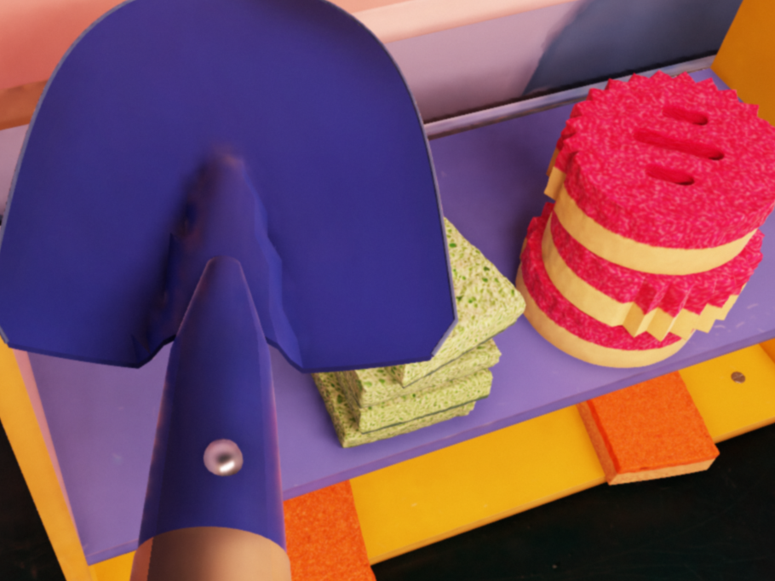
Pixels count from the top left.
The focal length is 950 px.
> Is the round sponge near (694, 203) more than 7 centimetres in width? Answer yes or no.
yes
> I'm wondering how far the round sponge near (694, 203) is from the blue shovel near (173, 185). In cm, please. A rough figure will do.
34 centimetres
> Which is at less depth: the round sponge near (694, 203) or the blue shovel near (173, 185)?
the blue shovel
